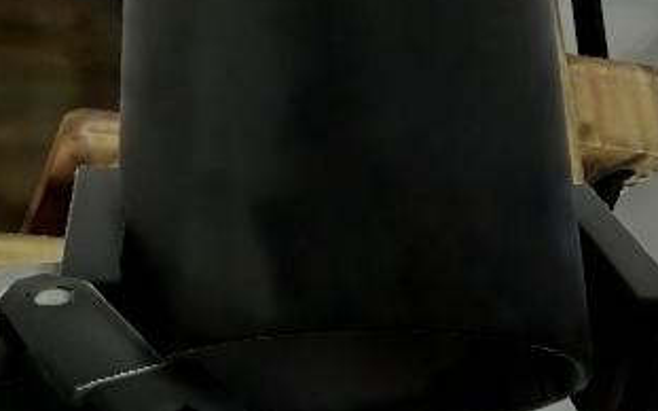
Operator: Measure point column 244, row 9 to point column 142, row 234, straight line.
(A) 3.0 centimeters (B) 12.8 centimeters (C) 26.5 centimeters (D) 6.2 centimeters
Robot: A
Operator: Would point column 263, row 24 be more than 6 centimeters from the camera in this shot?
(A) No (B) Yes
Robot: B
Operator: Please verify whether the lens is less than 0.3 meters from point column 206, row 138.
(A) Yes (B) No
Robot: A
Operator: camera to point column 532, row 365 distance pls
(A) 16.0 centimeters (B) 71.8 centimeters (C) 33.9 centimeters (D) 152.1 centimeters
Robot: A
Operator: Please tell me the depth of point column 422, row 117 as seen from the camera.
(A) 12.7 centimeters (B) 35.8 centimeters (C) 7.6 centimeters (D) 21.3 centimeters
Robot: A
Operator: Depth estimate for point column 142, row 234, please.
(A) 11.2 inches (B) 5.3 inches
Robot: B
